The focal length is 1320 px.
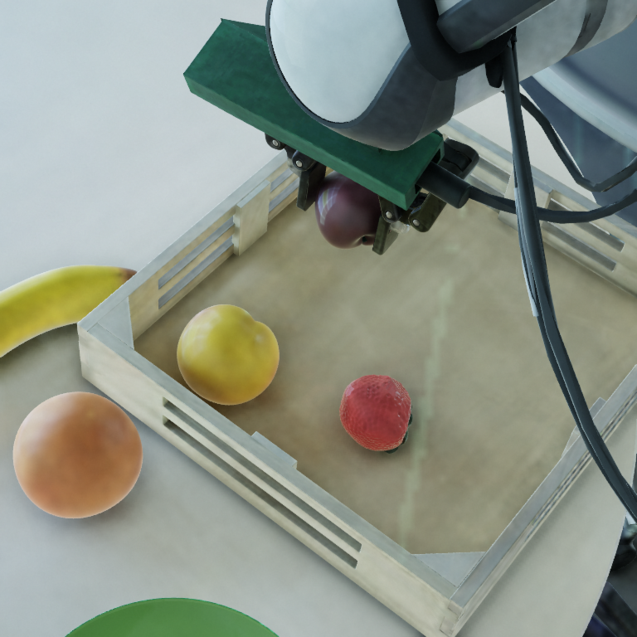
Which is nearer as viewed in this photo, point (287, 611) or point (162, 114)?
point (287, 611)

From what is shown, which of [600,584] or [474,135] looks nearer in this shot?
[600,584]

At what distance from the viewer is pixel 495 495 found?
0.80m

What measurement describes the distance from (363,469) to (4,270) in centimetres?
27.6

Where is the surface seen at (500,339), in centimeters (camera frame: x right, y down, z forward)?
(12.0, 1.4, 86.9)

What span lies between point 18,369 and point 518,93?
43.9 cm

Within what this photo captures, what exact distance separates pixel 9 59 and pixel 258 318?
11.99 inches

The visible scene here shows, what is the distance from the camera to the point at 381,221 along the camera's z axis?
2.650 feet

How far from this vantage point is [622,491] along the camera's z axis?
1.585 ft

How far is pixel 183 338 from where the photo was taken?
2.609ft

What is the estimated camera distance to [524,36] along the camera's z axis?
0.54 m

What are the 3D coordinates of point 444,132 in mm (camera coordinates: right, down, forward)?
(88, -130, 919)

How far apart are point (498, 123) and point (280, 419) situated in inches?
12.60

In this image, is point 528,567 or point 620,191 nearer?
point 528,567

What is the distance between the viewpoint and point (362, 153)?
64.5cm

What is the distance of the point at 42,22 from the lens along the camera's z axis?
102.0 cm

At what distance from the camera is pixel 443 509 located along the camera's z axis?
78.9 cm
